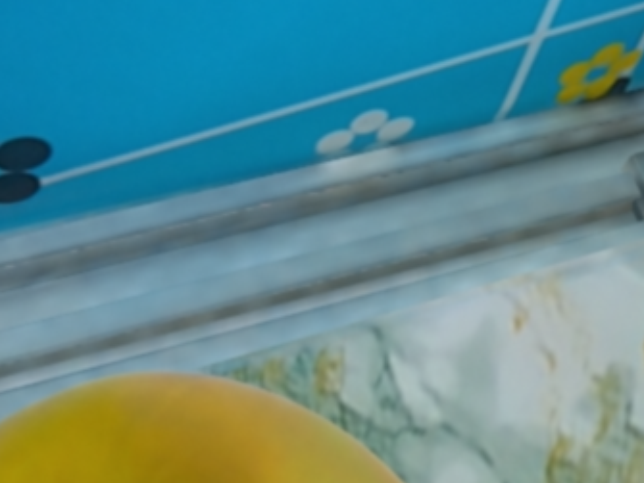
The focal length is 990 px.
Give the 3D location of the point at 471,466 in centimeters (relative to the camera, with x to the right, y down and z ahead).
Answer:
(4.3, 6.4, 27.4)

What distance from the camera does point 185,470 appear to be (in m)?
0.06

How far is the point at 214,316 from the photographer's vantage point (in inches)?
12.26

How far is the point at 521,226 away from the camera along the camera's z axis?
1.087 feet

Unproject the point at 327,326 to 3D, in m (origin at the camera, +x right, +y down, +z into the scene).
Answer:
(0.002, 0.027, 0.306)

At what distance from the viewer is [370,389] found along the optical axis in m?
0.28

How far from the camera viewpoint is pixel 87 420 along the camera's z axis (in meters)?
0.07

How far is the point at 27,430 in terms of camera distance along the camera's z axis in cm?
6.6

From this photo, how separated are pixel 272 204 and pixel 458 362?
0.10 m

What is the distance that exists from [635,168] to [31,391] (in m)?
0.22

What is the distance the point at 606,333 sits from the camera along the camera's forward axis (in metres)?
0.30

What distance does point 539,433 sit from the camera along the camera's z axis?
28.1 centimetres

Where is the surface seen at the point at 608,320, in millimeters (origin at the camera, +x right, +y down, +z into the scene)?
(88, 24, 301)

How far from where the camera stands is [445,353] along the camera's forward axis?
28.9cm
